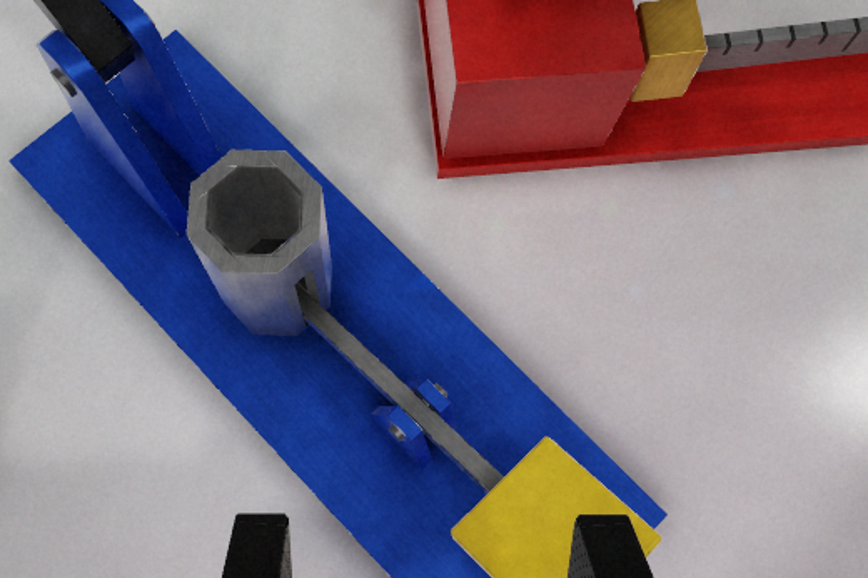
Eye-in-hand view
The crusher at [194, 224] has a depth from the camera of 23cm.
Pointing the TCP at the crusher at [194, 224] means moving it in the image up.
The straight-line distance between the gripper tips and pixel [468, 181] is 19cm.
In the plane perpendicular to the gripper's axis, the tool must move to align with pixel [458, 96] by 2cm to the right and 4cm up.
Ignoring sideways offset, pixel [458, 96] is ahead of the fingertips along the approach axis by 16cm.
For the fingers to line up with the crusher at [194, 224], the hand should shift 6cm to the left.
